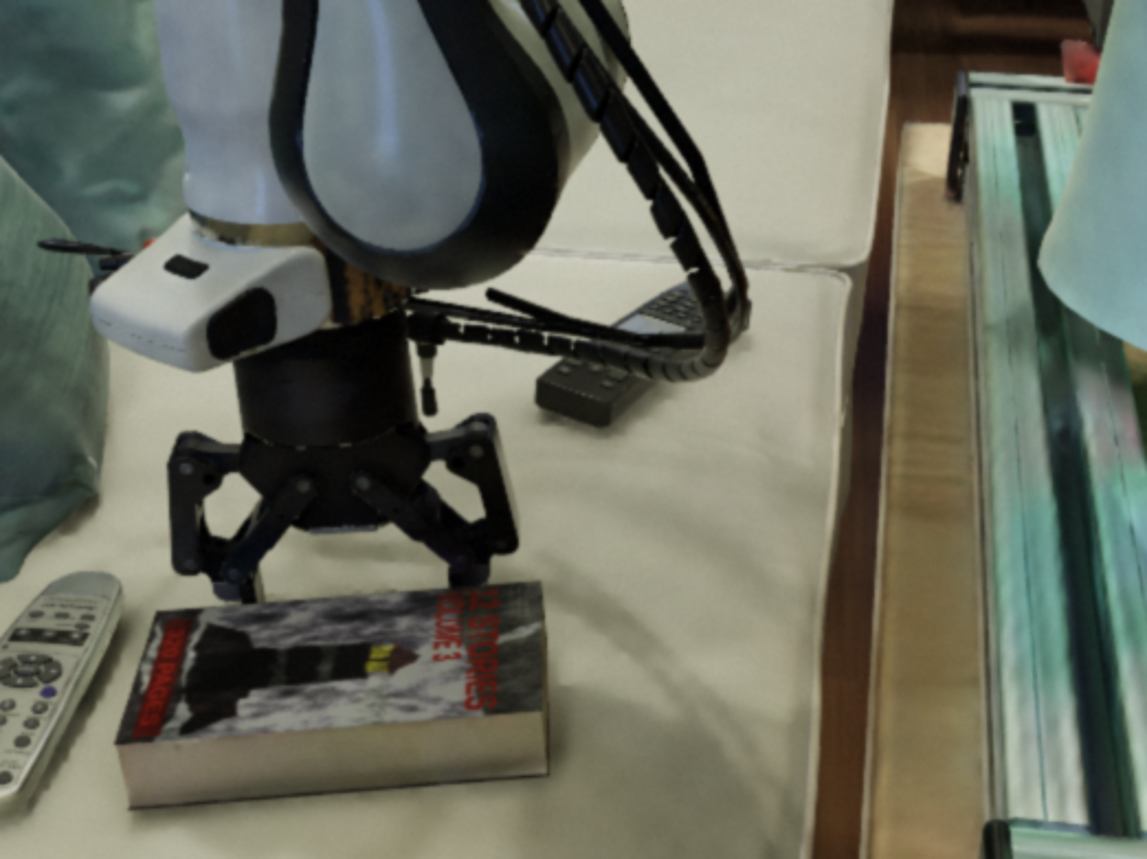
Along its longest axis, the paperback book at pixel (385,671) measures 17.4 cm.
